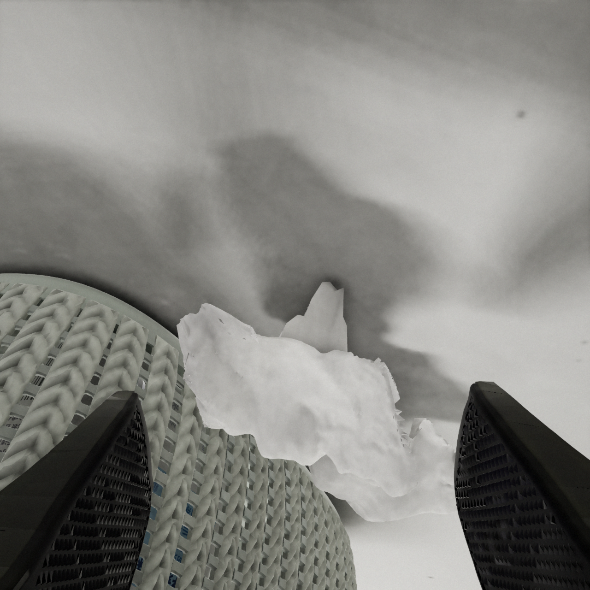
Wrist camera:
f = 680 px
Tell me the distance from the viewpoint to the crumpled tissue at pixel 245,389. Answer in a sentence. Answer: In camera coordinates, the crumpled tissue at pixel 245,389 has a depth of 113 millimeters.
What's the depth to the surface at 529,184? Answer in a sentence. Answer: The distance from the camera to the surface at 529,184 is 106 millimeters.
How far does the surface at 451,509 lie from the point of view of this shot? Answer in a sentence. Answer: From the lens, the surface at 451,509 is about 162 millimeters away.
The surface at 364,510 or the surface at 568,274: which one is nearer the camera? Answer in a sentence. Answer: Of the surface at 364,510 and the surface at 568,274, the shallower in depth is the surface at 568,274.
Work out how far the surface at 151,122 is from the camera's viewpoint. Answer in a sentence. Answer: Along the camera's viewing axis, the surface at 151,122 is 113 millimeters out.
